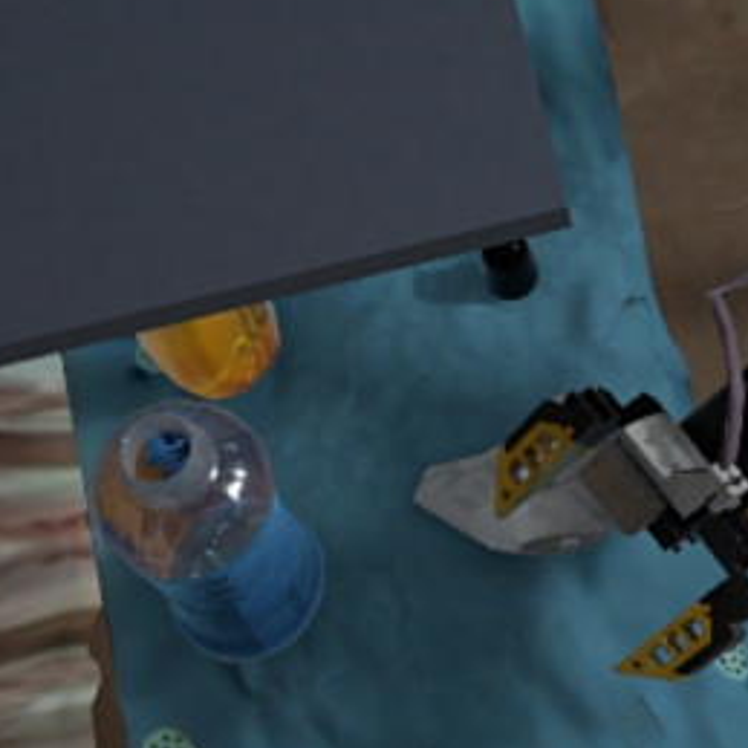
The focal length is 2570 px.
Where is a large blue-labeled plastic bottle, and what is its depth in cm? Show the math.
Location: (246, 576)
Edge pixels: (150, 581), (274, 473)
Size in the image = √((274 - 150)² + (581 - 473)²) = 164 px
Real size ≈ 8.0 cm
Distance from the camera = focal length · real size / size in the image = 2570 · 8.0 / 164 = 125.4 cm
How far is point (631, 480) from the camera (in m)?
1.199
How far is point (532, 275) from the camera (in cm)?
149.5
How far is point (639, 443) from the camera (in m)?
1.210
